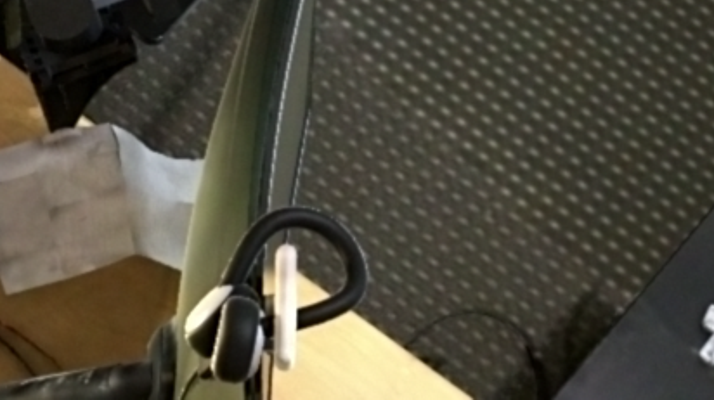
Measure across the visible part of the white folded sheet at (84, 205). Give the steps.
Real size ≈ 13.5 cm
Edge pixels: (74, 128), (94, 269)
Apparent size = √((94 - 74)² + (269 - 128)²) = 142 px
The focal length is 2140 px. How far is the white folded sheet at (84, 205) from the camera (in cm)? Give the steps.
Depth = focal length · real size / apparent size = 2140 · 13.5 / 142 = 203.5 cm
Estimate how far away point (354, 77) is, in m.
3.073
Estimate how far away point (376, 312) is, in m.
2.923
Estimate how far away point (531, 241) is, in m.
2.987
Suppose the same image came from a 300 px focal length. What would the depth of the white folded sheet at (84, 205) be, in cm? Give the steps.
Depth = focal length · real size / apparent size = 300 · 13.5 / 142 = 28.5 cm
